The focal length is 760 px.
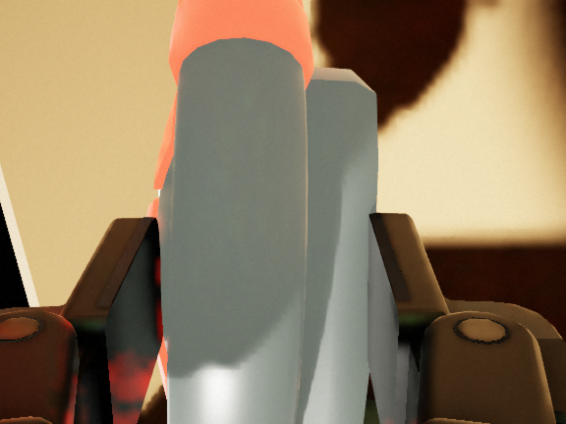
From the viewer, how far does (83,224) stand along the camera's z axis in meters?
0.252

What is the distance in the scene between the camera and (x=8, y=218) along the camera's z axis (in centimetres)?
24.4

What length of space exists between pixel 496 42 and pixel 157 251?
0.120 metres

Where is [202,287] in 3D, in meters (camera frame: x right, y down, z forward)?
(-0.010, 0.009, 0.095)

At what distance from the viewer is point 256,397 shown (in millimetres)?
98

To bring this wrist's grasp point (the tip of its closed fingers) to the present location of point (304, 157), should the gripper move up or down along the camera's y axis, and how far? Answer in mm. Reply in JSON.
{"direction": "up", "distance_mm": 17}

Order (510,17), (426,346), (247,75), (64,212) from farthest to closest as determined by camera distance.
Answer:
(64,212) > (510,17) > (247,75) > (426,346)

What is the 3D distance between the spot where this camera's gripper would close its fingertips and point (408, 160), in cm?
12.0

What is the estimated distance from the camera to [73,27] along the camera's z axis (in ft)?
0.829

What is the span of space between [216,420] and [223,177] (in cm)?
3.2

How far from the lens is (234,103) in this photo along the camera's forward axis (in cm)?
9.9

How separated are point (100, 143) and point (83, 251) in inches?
1.45

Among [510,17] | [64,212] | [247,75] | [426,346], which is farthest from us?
[64,212]

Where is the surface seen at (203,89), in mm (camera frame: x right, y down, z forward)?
(-10, -16, 101)

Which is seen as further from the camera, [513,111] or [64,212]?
[64,212]

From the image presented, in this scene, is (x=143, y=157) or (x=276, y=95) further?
(x=143, y=157)

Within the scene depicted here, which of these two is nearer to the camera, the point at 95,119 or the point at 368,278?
the point at 368,278

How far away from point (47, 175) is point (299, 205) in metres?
0.166

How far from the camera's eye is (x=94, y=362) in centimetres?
8.7

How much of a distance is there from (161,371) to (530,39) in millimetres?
126

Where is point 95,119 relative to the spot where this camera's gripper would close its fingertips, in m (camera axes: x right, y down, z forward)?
(-0.059, -0.041, 0.130)

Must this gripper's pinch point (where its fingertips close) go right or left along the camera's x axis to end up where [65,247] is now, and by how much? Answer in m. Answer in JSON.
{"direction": "left", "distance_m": 0.067}

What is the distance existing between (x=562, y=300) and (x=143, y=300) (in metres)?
0.134

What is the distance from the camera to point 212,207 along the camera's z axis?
0.312 feet

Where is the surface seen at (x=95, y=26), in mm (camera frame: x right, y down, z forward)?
(-63, -63, 258)

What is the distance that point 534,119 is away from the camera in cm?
19.7

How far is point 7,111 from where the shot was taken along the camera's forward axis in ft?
0.783
